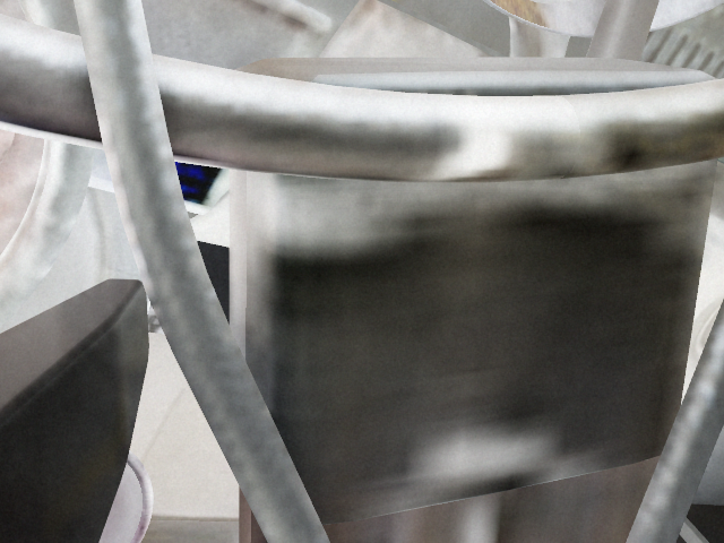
Prompt: How far do you reckon the spot at pixel (665,284) is from the mesh strainer seen at (226,385)? Tell me briefly.
Response: 4.9cm

Prompt: depth from camera for the mesh strainer seen at (226,385)
Tell me briefly.
Response: It's about 5.3cm away.

Prompt: Compute the depth of the spot at pixel (665,284) in camera coordinates. Tell me briefly.
Response: Somewhere near 8.7cm.

Prompt: Where along the depth axis is the spot at pixel (500,397), counting from the camera? Tell me briefly.
Response: Around 8.3cm.

Prompt: Tell me the distance from the viewpoint to the spot at pixel (658,108). Tell me briefly.
Response: Around 7.7cm.

Prompt: Checking: how far is the spot at pixel (355,205) from my camera right now? Tell me briefly.
Response: The spot at pixel (355,205) sits about 7.2cm away.

Prompt: camera to the spot at pixel (63,494) distance pls
Tell me briefly.
Response: It's 8.6cm away.

